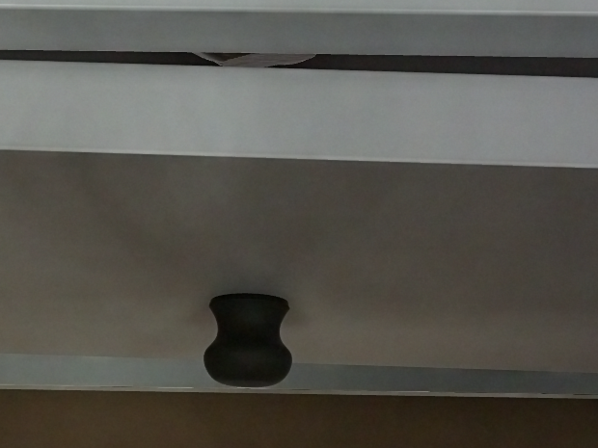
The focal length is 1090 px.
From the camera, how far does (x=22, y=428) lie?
58.8 cm

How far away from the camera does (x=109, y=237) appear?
21.6 cm

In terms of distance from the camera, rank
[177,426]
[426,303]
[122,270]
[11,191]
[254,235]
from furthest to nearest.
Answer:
[177,426]
[426,303]
[122,270]
[254,235]
[11,191]

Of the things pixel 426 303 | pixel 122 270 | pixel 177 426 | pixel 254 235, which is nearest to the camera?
pixel 254 235

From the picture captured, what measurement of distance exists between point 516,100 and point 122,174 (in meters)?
0.065

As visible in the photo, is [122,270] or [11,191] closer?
[11,191]

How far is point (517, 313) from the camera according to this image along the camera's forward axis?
0.907 ft

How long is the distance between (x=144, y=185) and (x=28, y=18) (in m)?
0.037

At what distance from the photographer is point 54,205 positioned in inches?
7.75

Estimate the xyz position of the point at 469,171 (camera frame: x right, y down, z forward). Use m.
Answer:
(0.027, -0.008, 0.177)

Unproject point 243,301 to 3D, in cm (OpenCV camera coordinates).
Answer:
(-1.3, 1.8, 26.0)

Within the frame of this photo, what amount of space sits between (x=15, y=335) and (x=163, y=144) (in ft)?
0.544

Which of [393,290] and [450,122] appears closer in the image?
[450,122]

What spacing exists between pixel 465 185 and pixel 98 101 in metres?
0.062

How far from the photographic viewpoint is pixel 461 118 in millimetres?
176

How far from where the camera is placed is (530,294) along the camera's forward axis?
25.7cm

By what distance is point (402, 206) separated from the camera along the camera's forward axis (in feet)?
0.639

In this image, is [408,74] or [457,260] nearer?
[408,74]

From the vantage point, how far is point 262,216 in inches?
7.93

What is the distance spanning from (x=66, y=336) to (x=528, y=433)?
0.354m

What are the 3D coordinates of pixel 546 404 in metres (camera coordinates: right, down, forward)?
(0.135, 0.098, 0.609)

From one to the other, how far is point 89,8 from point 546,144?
7.4cm

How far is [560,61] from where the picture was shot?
1.146ft
